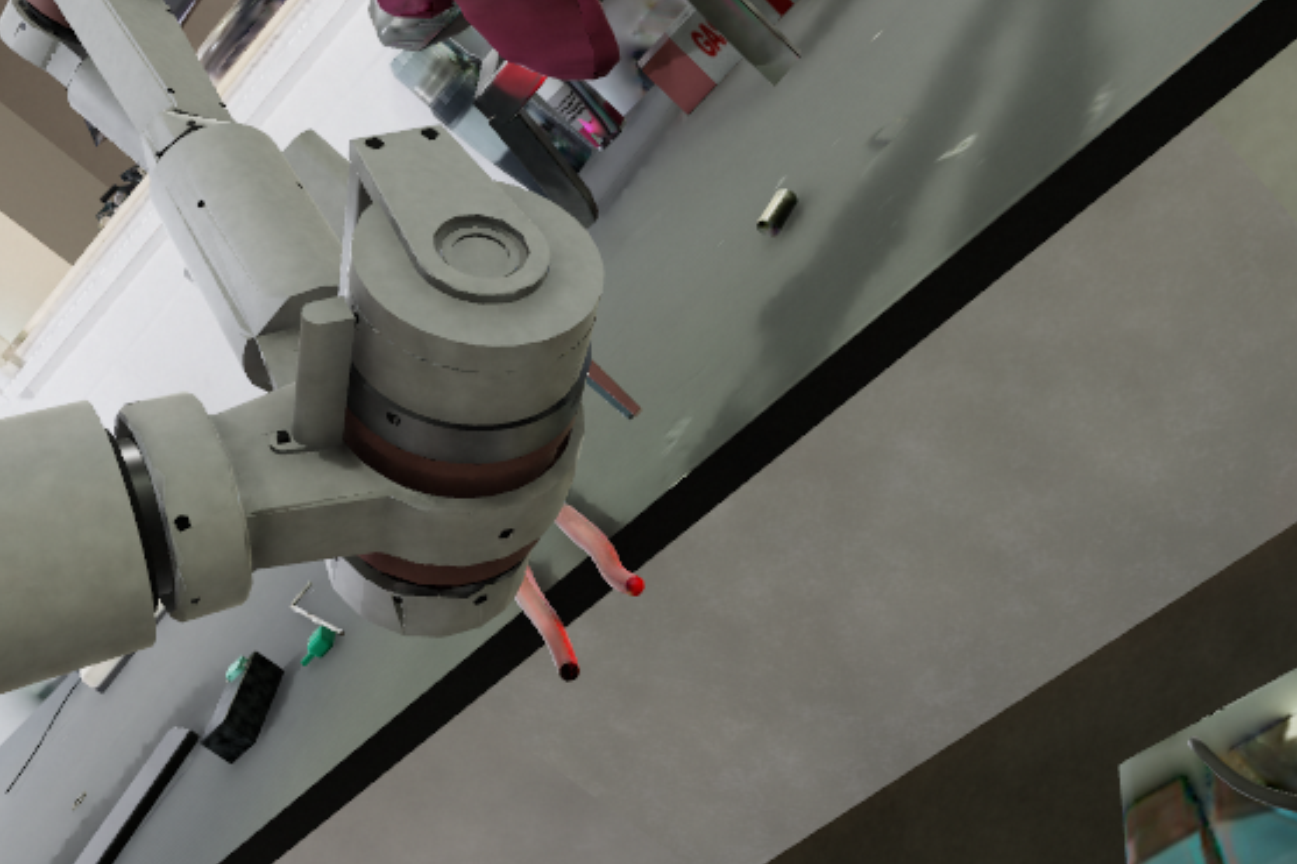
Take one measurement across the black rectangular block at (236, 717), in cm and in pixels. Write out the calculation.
Actual span ≈ 7.8 cm
Edge pixels: (221, 756), (262, 655)
Apparent span = √((262 − 221)² + (756 − 655)²) = 109 px
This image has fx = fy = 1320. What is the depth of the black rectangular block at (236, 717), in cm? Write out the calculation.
Distance = focal length × actual span / apparent span = 1320 × 7.8 / 109 = 94.5 cm
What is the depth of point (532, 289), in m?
0.331
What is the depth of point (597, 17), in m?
0.902
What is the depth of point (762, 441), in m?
0.639
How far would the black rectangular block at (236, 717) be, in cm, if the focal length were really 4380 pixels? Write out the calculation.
Distance = focal length × actual span / apparent span = 4380 × 7.8 / 109 = 313.4 cm
